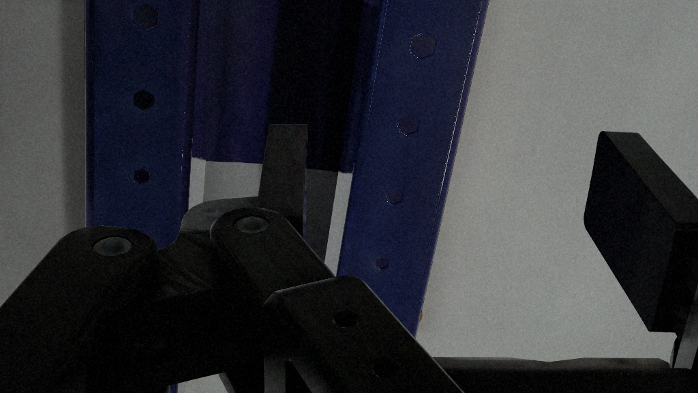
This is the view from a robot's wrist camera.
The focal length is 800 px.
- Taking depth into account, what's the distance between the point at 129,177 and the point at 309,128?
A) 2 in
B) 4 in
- B
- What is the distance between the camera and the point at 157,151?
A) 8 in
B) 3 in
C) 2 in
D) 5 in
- A
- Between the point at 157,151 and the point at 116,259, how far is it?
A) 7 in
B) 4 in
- B
